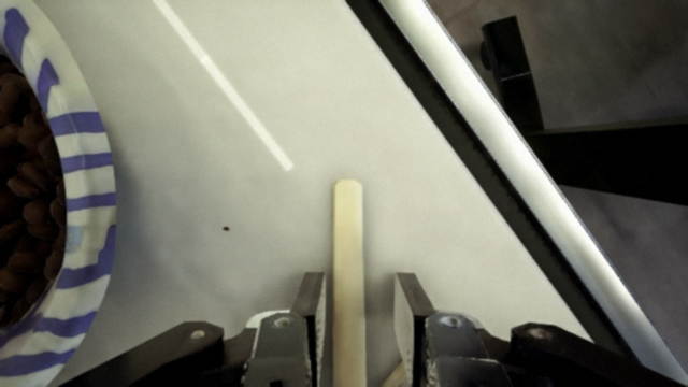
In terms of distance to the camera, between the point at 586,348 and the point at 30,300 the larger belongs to the point at 30,300.
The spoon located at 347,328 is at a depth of 13.4 centimetres.
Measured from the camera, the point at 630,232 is 101.3 centimetres away.
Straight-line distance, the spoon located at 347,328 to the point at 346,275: 1.9 centimetres.
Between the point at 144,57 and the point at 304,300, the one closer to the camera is the point at 304,300.
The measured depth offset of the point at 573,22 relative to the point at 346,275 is 81.3 centimetres.
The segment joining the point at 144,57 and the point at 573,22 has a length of 111.2 centimetres.
